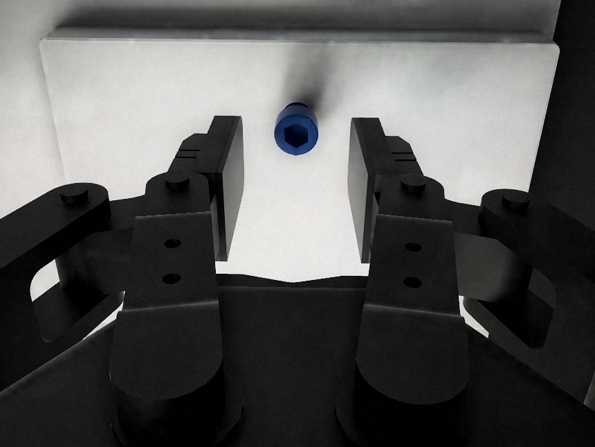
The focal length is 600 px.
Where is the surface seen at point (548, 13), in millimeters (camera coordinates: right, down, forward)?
(75, -63, 180)

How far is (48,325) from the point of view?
4.35 inches

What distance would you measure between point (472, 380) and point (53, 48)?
15.2cm

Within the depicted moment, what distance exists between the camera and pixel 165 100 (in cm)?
18.1

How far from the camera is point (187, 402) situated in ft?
0.201

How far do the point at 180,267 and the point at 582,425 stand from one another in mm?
54

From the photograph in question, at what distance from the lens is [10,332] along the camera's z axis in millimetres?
97

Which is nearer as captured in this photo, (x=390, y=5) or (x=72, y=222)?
(x=72, y=222)

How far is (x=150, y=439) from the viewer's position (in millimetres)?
63

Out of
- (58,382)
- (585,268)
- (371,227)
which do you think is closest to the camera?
(58,382)

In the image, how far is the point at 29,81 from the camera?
0.630ft

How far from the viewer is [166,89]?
179 mm

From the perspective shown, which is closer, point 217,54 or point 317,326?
point 317,326

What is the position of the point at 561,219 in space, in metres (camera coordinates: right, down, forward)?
(0.047, -0.001, 0.107)

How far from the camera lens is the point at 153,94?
18.0 cm

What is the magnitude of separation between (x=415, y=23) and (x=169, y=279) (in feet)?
0.429

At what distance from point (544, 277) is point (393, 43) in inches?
4.70

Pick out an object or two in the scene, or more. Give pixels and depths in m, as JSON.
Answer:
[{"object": "small blue bolt", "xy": [290, 137], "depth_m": 0.175}]
